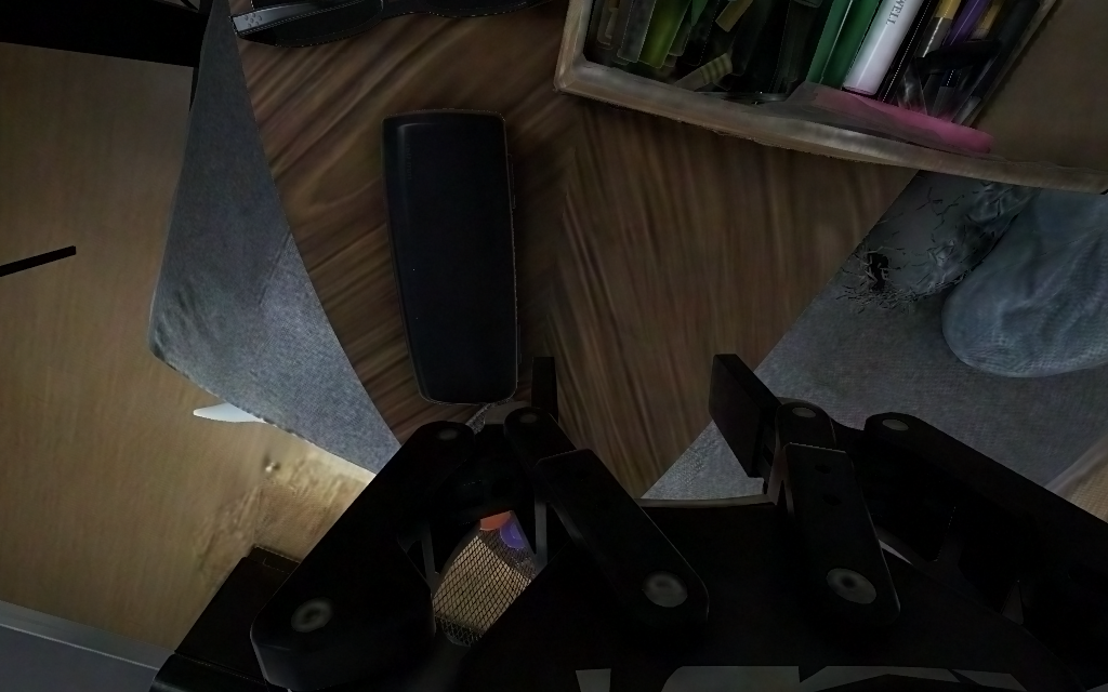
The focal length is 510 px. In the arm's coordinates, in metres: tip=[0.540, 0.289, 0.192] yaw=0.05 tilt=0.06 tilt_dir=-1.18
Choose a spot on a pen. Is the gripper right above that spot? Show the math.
Pen: pixel (1026, 10)
Spot straight below the gripper: (587, 266)
Error right in the picture ≈ 0.168 m
Error up in the picture ≈ 0.116 m
Picture right, in the arm's axes = (cos(yaw), sin(yaw)) = (cos(0.05), sin(0.05)) = (0.999, 0.050)
Picture up, in the arm's axes = (-sin(yaw), cos(yaw)) = (-0.050, 0.999)
Move = error right × picture right + error up × picture up = 0.168 × (0.999, 0.050) + 0.116 × (-0.050, 0.999) = (0.162, 0.124) m
New position = tip + move = (0.540, 0.289) + (0.162, 0.124) = (0.702, 0.413) m
Distance to move = √(0.162² + 0.124²) = 0.204 m
Lined up (within 0.02 m)? 0.204 ≥ 0.02, so no
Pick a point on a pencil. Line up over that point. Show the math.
Pencil: pixel (938, 29)
Spot straight below the gripper: (587, 266)
Error right in the picture ≈ 0.138 m
Error up in the picture ≈ 0.109 m
Picture right, in the arm's axes = (cos(yaw), sin(yaw)) = (cos(0.05), sin(0.05)) = (0.999, 0.050)
Picture up, in the arm's axes = (-sin(yaw), cos(yaw)) = (-0.050, 0.999)
Move = error right × picture right + error up × picture up = 0.138 × (0.999, 0.050) + 0.109 × (-0.050, 0.999) = (0.132, 0.116) m
New position = tip + move = (0.540, 0.289) + (0.132, 0.116) = (0.672, 0.405) m
Distance to move = √(0.132² + 0.116²) = 0.176 m
Lined up already (within 0.02 m)? 0.176 ≥ 0.02, so no
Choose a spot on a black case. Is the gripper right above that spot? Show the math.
Black case: pixel (448, 247)
Spot straight below the gripper: (587, 266)
Error right in the picture ≈ -0.072 m
Error up in the picture ≈ 0.021 m
Picture right, in the arm's axes = (cos(yaw), sin(yaw)) = (cos(0.05), sin(0.05)) = (0.999, 0.050)
Picture up, in the arm's axes = (-sin(yaw), cos(yaw)) = (-0.050, 0.999)
Move = error right × picture right + error up × picture up = -0.072 × (0.999, 0.050) + 0.021 × (-0.050, 0.999) = (-0.073, 0.017) m
New position = tip + move = (0.540, 0.289) + (-0.073, 0.017) = (0.467, 0.306) m
Distance to move = √((-0.073)² + 0.017²) = 0.075 m
Lined up (within 0.02 m)? 0.075 ≥ 0.02, so no
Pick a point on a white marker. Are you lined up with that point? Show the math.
White marker: pixel (891, 27)
Spot straight below the gripper: (587, 266)
Error right in the picture ≈ 0.116 m
Error up in the picture ≈ 0.110 m
Picture right, in the arm's axes = (cos(yaw), sin(yaw)) = (cos(0.05), sin(0.05)) = (0.999, 0.050)
Picture up, in the arm's axes = (-sin(yaw), cos(yaw)) = (-0.050, 0.999)
Move = error right × picture right + error up × picture up = 0.116 × (0.999, 0.050) + 0.110 × (-0.050, 0.999) = (0.110, 0.116) m
New position = tip + move = (0.540, 0.289) + (0.110, 0.116) = (0.650, 0.405) m
Distance to move = √(0.110² + 0.116²) = 0.160 m
Lined up (within 0.02 m)? 0.160 ≥ 0.02, so no
